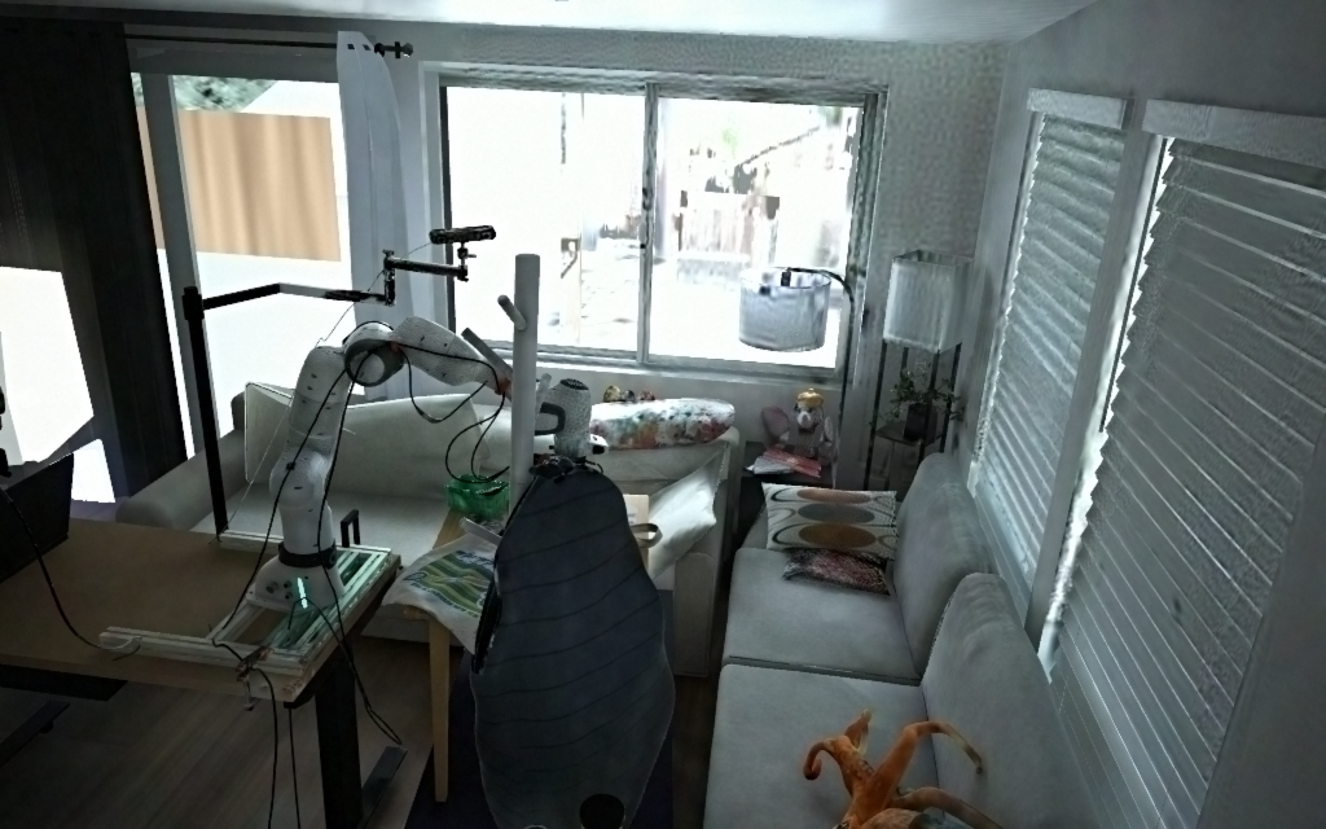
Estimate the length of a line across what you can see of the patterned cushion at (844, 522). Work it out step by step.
True size ≈ 44.8 cm
Opposite edges: (767, 518), (897, 526)
Apparent size = √((897 - 767)² + (526 - 518)²) = 130 px
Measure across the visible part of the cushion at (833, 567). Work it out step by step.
True size ≈ 33.9 cm
Opposite edges: (784, 560), (885, 575)
Apparent size = √((885 - 784)² + (575 - 560)²) = 102 px
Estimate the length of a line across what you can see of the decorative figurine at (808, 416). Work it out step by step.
True size ≈ 27.6 cm
Opposite edges: (808, 390), (808, 457)
Apparent size = 457 - 390 = 67 px
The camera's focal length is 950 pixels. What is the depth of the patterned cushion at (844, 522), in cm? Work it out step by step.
Depth = focal length · true size / apparent size = 950 · 44.8 / 130 = 327.4 cm
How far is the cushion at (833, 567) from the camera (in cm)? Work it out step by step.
Depth = focal length · true size / apparent size = 950 · 33.9 / 102 = 315.7 cm
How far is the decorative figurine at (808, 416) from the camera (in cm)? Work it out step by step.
Depth = focal length · true size / apparent size = 950 · 27.6 / 67 = 391.3 cm
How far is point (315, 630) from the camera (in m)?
2.183
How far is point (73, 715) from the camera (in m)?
3.019
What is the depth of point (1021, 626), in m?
2.296
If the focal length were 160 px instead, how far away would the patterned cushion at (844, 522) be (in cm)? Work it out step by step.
Depth = focal length · true size / apparent size = 160 · 44.8 / 130 = 55.1 cm
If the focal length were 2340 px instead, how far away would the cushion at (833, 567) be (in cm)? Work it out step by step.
Depth = focal length · true size / apparent size = 2340 · 33.9 / 102 = 777.7 cm
